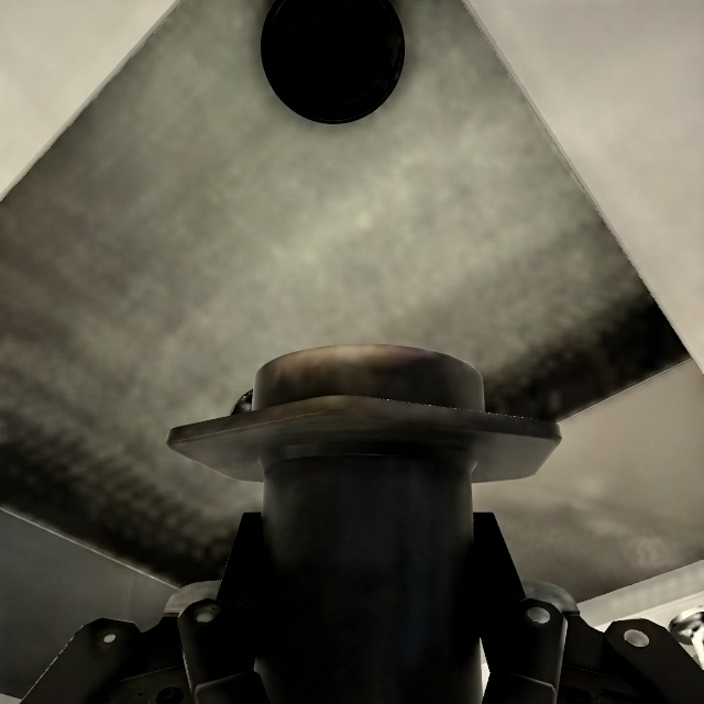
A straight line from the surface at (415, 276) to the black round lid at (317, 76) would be 0.15 m long.
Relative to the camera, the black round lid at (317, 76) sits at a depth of 0.33 m.
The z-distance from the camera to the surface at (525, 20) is 0.16 m.
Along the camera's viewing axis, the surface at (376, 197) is 0.38 m out.
